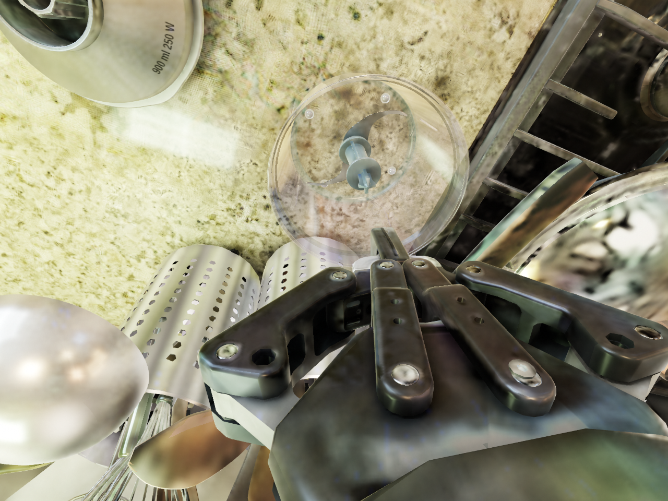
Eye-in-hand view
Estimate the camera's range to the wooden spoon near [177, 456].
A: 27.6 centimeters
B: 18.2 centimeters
B

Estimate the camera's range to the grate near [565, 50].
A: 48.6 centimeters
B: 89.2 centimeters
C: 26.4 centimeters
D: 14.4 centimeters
C

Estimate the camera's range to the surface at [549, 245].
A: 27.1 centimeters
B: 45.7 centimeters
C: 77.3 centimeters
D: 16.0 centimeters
A

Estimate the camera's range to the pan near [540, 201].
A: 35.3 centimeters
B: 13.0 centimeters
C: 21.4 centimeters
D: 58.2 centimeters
C

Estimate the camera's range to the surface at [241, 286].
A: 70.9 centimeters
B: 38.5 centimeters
B

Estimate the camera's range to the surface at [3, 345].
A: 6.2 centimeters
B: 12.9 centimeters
B

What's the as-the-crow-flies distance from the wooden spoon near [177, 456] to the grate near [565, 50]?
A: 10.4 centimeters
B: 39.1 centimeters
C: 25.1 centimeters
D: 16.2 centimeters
B

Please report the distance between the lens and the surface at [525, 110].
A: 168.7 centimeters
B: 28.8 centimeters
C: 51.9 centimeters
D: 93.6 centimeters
B

